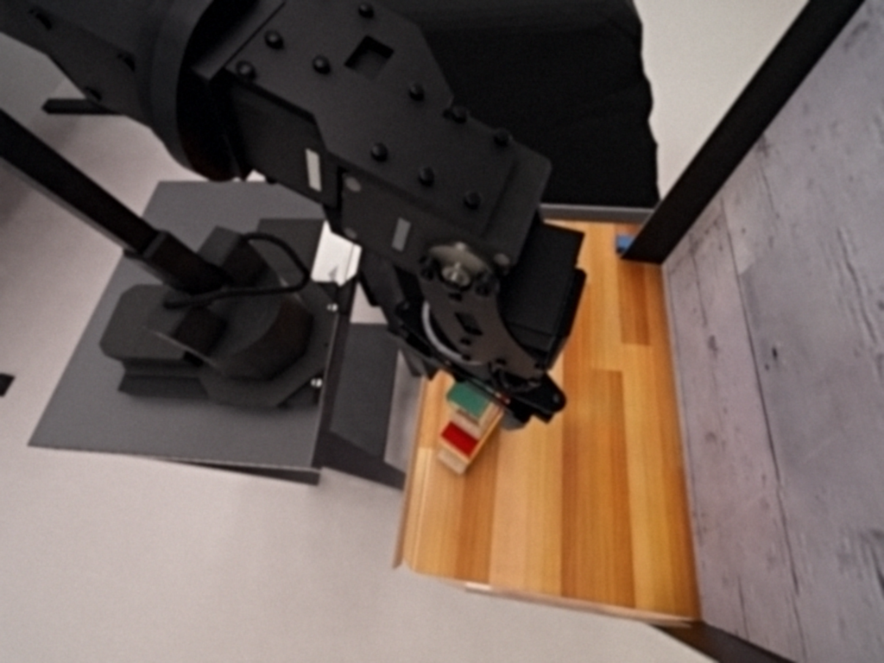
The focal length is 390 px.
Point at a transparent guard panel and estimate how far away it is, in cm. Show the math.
Position in the image: (628, 617)
Edges: (465, 590), (679, 626)
Span in pixels = sqrt((679 - 465)^2 + (626 - 590)^2) = 217 px
True span ≈ 16.6 cm
Distance from the camera = focal length * true span / span in pixels = 390 * 16.6 / 217 = 29.8 cm
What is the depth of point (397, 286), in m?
0.75
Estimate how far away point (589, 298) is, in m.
0.45
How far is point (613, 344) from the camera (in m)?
0.43
